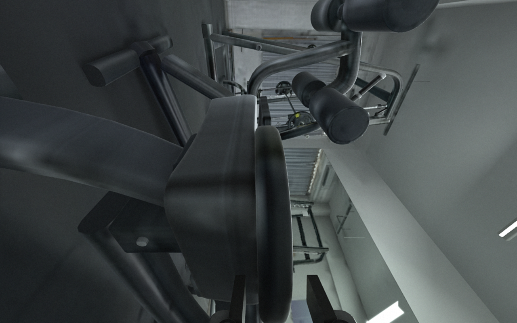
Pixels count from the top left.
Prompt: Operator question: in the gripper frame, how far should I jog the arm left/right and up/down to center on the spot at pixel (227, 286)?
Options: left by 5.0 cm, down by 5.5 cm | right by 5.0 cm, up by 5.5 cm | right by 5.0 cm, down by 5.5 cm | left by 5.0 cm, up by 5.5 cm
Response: left by 5.0 cm, down by 5.5 cm

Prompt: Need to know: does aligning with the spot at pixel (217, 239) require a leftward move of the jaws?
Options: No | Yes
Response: Yes

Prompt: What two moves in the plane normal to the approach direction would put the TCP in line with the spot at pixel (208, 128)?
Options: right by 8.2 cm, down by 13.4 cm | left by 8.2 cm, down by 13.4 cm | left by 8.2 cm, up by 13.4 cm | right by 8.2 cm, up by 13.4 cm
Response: left by 8.2 cm, up by 13.4 cm

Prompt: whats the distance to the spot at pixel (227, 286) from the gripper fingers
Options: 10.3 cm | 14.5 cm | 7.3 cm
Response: 10.3 cm

